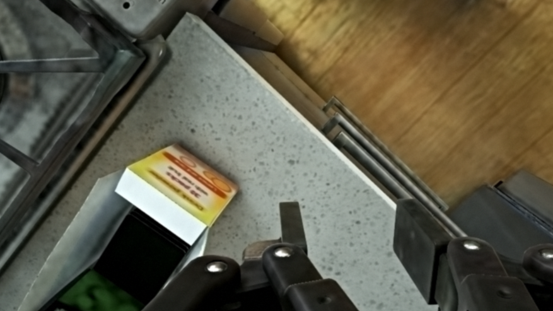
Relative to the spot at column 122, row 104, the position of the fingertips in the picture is lower.
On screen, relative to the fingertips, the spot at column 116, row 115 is higher.
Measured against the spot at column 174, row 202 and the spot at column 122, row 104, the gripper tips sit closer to the spot at column 174, row 202.
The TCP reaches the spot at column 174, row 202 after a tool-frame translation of 0.087 m left, 0.037 m down and 0.119 m forward.
